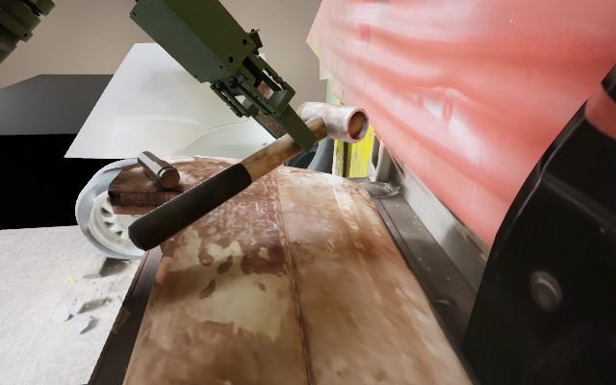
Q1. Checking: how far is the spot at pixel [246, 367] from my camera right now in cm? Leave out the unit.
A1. 27.3

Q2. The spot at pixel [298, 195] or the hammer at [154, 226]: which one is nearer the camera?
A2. hammer at [154, 226]

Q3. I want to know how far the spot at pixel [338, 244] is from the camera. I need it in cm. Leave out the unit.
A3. 44.8

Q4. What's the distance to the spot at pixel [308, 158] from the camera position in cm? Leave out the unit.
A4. 212.2

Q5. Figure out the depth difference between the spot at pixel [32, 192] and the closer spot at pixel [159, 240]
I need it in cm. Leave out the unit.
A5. 124.2

